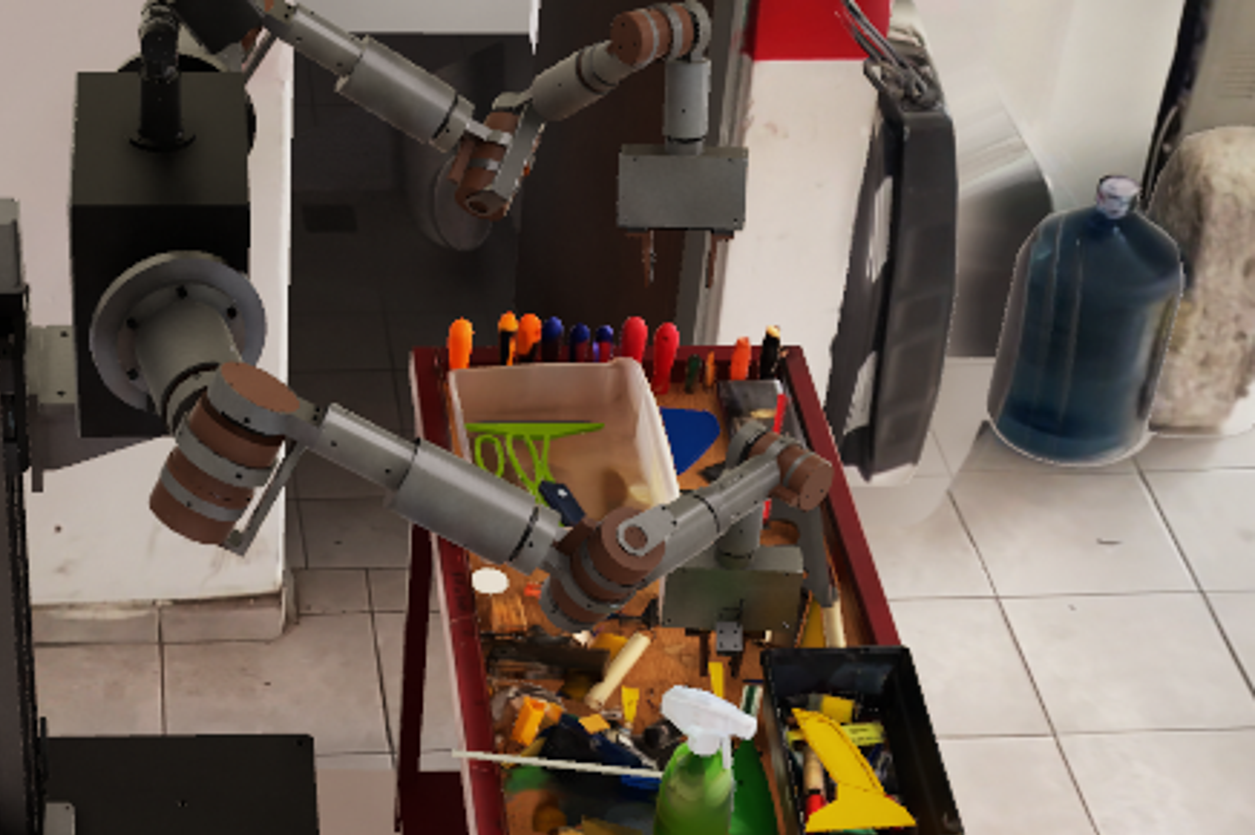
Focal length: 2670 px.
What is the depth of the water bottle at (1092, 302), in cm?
466.8
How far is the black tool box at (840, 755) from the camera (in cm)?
271.9
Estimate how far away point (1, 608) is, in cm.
303.9
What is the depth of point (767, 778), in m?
2.801
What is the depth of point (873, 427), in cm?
419.0
